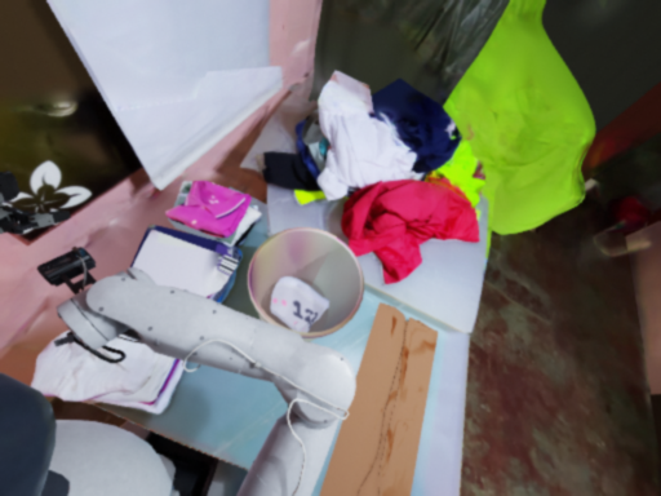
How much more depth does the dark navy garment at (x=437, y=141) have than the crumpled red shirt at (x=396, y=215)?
Around 163 mm deeper.

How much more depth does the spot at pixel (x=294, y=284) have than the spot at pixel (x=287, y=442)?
Around 569 mm deeper.

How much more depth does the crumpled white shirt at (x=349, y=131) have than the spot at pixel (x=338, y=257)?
Around 161 mm deeper.

